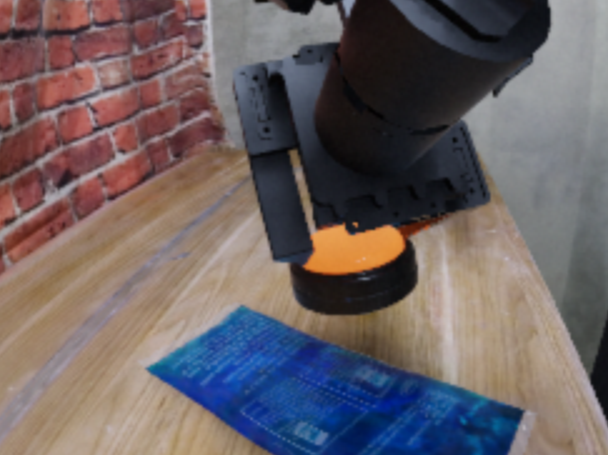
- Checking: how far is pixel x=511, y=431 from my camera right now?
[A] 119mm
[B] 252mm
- B
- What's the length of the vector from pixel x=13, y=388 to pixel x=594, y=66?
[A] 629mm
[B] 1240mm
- B
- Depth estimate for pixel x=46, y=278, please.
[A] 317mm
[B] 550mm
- B
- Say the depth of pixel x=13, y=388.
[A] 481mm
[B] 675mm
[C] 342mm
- C
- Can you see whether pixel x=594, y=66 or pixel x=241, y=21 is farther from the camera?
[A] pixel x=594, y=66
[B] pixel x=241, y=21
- B
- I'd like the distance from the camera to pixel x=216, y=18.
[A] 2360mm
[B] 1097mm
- B
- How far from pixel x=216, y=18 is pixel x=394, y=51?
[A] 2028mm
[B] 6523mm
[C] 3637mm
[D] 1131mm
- D
